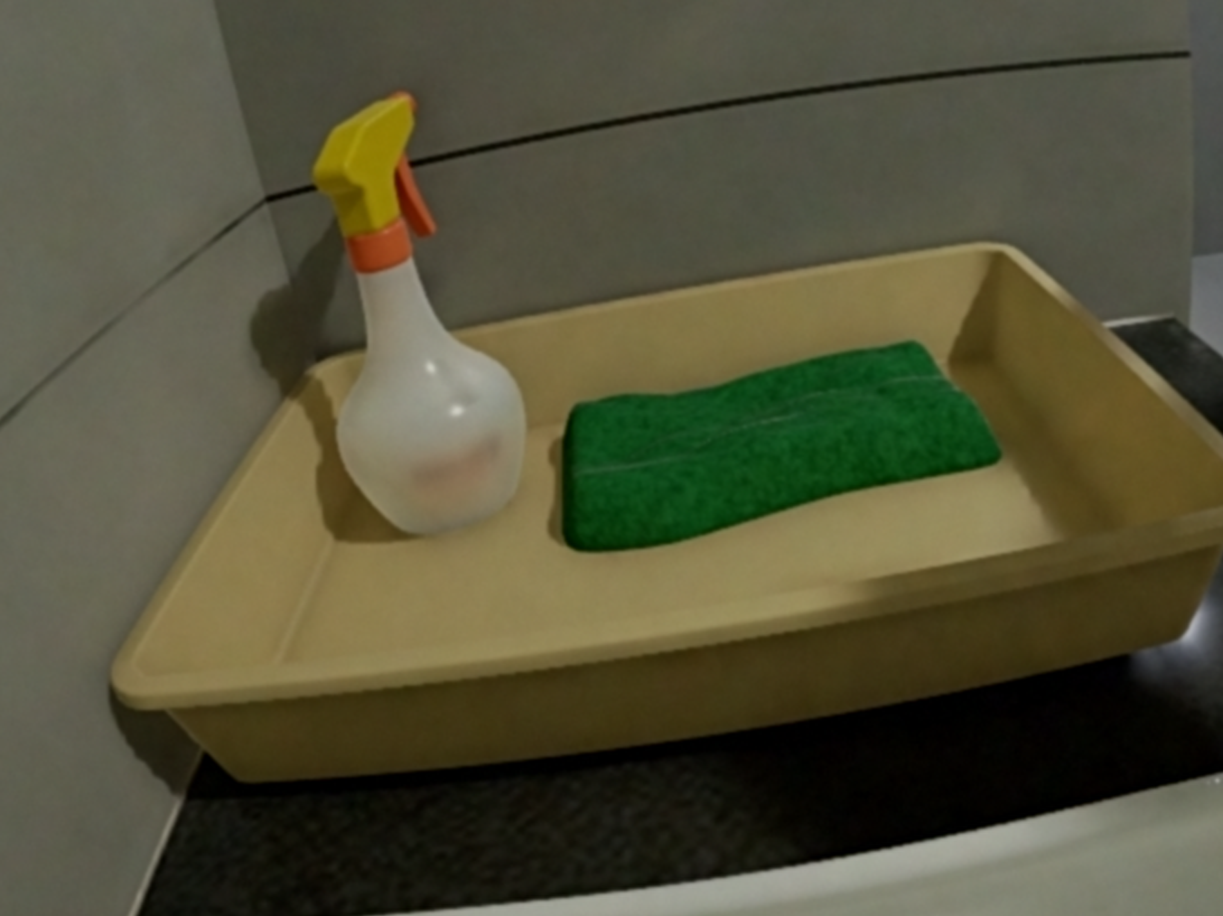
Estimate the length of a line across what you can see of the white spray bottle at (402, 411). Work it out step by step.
Actual span ≈ 8.5 cm
Edges: (342, 462), (476, 351)
Apparent span = √((476 − 342)² + (462 − 351)²) = 174 px
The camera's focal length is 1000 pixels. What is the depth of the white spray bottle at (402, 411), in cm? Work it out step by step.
Distance = focal length × actual span ÷ apparent span = 1000 × 8.5 ÷ 174 = 48.9 cm
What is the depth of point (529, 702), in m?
0.314
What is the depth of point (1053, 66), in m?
0.499
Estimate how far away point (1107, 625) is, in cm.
31.4
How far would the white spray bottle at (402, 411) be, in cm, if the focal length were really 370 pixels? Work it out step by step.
Distance = focal length × actual span ÷ apparent span = 370 × 8.5 ÷ 174 = 18.1 cm
